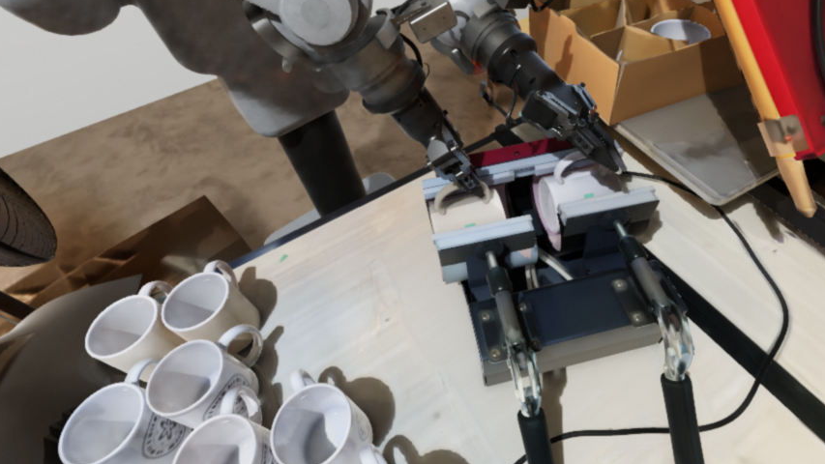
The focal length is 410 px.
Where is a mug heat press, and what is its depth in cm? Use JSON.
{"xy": [568, 275], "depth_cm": 57.5}
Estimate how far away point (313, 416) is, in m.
0.498
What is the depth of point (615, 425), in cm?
48.7
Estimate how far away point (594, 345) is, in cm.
47.9
